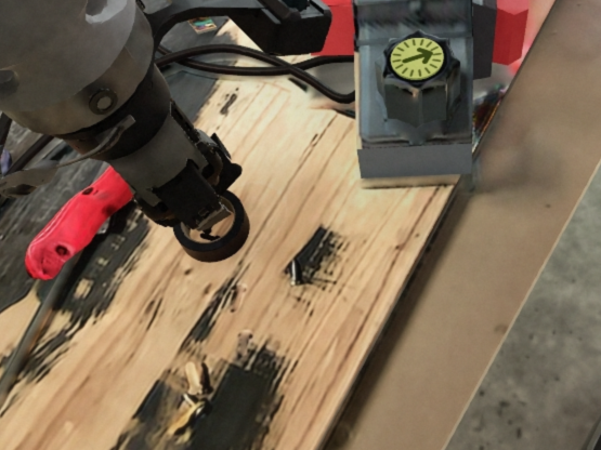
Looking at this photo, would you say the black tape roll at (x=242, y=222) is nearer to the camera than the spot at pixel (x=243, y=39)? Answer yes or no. yes
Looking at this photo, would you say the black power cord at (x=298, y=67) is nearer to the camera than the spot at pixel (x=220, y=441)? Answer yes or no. no
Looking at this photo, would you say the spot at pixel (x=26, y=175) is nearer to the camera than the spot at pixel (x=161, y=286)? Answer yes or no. yes
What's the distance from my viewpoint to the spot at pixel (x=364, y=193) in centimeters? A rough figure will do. 50 cm
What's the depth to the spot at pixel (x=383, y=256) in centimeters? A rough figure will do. 48 cm
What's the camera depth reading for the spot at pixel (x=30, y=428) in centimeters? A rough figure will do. 46 cm
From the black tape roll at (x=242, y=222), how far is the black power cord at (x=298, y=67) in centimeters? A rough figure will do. 14 cm
